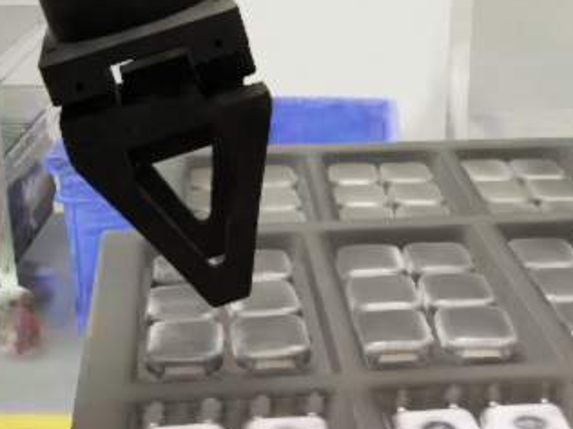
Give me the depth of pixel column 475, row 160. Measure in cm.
Approx. 93.7 cm.

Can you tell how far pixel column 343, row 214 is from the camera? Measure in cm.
Approx. 82.8 cm.

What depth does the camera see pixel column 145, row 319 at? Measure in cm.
Approx. 62.5 cm.

